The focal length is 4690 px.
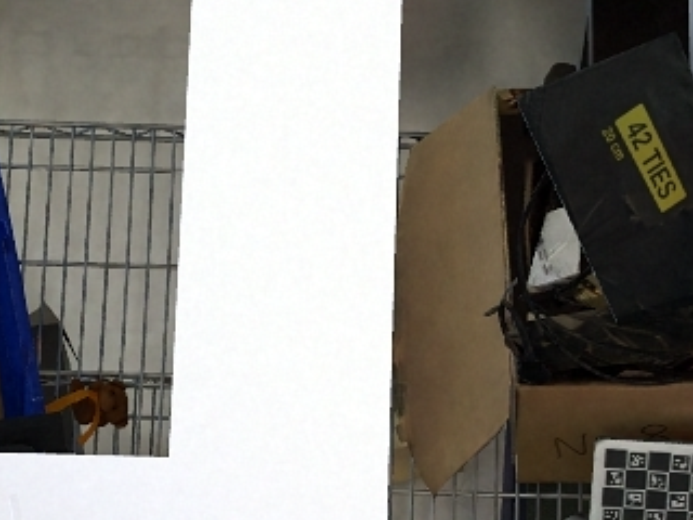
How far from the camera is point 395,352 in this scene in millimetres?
4496

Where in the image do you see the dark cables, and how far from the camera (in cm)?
(579, 330), 426.3 cm

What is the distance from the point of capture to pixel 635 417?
4.321 metres

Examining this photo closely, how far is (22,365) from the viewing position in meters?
4.390

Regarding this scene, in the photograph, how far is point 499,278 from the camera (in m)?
4.321

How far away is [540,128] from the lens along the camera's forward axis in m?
4.343

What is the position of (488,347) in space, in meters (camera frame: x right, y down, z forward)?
(0.131, 0.081, 4.335)

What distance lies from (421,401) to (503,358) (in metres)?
0.182

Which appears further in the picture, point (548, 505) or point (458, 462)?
point (548, 505)

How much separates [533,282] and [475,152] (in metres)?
0.164

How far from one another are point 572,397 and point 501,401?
0.065 metres

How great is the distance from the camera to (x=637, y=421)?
14.203ft

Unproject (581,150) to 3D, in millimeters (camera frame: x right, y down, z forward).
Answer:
(217, -101, 4323)

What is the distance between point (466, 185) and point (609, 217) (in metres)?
0.201

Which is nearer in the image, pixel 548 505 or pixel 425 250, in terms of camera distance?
pixel 425 250

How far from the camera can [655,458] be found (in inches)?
169.08

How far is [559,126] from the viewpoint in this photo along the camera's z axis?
434.0cm

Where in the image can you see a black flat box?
[611, 139]
